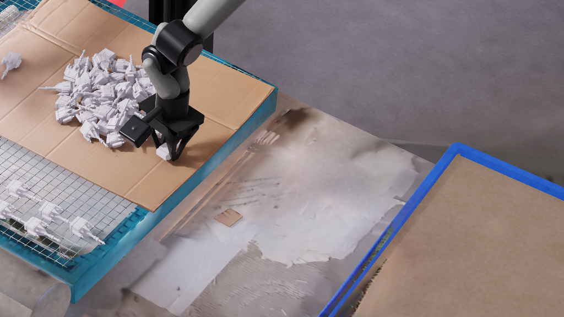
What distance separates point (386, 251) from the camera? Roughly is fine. The distance between the camera and point (386, 251) comes out to 2.9 m.
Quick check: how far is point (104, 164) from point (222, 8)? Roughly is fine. Straight-line distance, point (104, 164) to point (222, 8): 0.4 m.
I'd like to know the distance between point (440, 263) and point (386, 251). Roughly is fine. The real-world distance between point (440, 263) and point (386, 251) is approximately 0.1 m.
